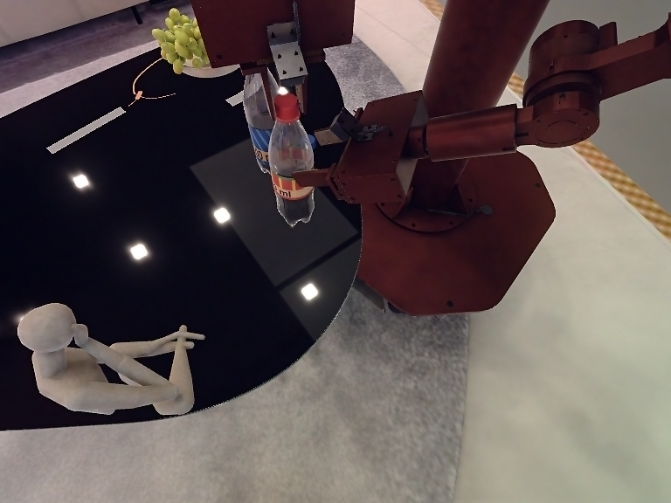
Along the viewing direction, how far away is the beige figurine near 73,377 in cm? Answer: 30.8 centimeters
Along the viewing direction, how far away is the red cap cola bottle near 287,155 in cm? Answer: 44.3 centimeters
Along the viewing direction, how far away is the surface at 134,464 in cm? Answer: 74.1 centimeters
